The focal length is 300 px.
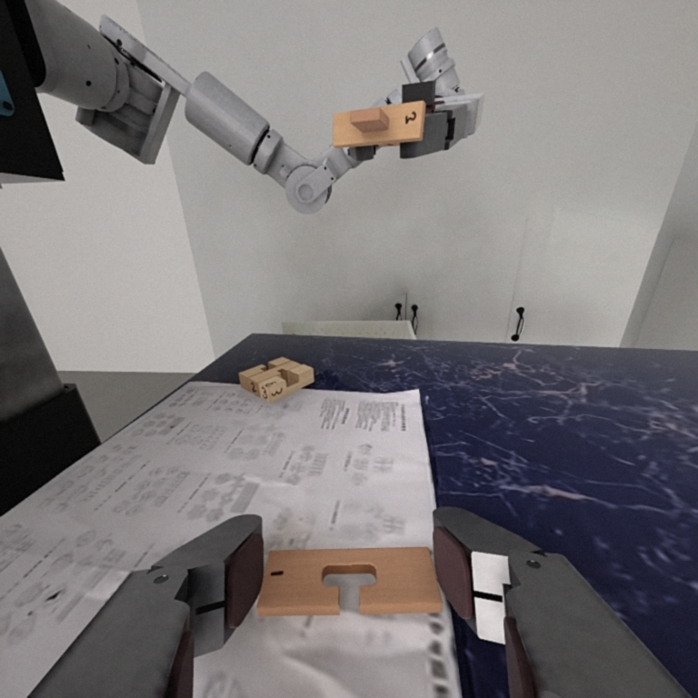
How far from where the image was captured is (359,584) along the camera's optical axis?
0.530 feet

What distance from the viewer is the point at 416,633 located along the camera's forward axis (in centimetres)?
14.2

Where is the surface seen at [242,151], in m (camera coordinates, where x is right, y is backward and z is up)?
(-0.209, -0.587, 0.387)

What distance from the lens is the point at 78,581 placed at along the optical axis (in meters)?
0.167

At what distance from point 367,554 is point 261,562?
5.8 centimetres

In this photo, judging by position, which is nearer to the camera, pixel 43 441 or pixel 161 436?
pixel 161 436

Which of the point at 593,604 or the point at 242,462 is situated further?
the point at 242,462

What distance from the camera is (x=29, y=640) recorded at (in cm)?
14.4

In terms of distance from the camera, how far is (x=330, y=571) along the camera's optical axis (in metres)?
0.166

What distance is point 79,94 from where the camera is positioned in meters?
0.446

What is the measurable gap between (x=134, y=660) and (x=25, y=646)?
0.130 metres

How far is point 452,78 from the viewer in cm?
57.7

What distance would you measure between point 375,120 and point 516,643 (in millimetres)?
334

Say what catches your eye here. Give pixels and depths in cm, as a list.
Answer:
- light wood puzzle block [301, 375]: 35.5 cm
- flat light wood bar [363, 117]: 26.4 cm

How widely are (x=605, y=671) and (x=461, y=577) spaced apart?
0.207 ft

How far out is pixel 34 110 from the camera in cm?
33.5

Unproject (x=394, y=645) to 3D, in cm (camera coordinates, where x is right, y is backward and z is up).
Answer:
(2.1, -13.8, -13.7)
